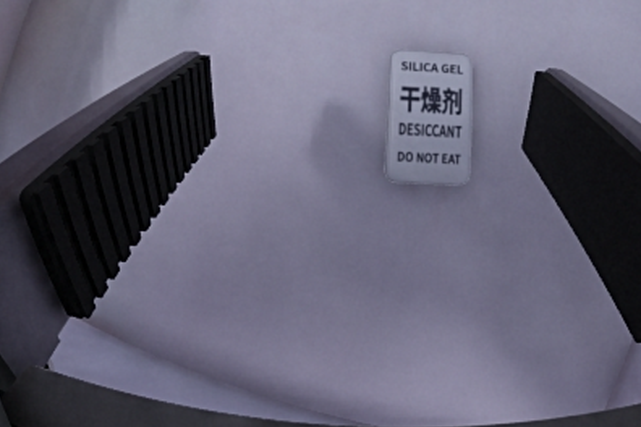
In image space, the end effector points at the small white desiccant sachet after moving down.
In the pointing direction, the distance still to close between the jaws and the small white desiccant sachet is 2.1 cm.
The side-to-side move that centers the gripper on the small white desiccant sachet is 1.7 cm to the right.
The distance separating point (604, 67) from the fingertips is 9.7 cm.
